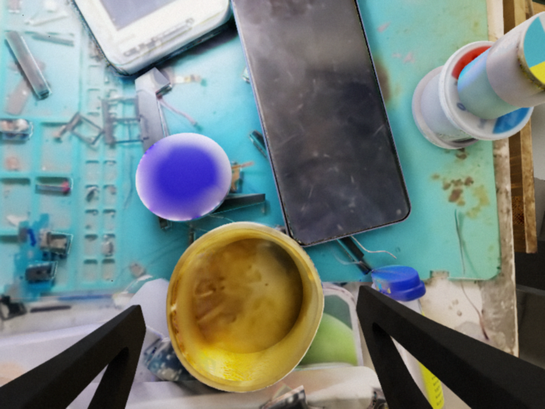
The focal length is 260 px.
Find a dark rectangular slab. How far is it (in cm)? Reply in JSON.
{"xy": [377, 82], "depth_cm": 16.1}
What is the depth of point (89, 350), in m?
0.073
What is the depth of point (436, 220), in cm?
17.0
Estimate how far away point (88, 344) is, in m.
0.075
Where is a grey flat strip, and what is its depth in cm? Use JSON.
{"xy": [147, 112], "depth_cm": 15.5}
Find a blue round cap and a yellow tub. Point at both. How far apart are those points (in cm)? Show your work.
Blue round cap: at (169, 191), depth ≈ 13.6 cm
Yellow tub: at (270, 298), depth ≈ 14.5 cm
Offset in the image plane ≈ 7.8 cm
Depth offset = 14.5 - 13.6 = 0.9 cm
Total distance = sqrt(offset in the image plane^2 + depth offset^2) = sqrt(7.8^2 + 0.9^2) = 7.9 cm
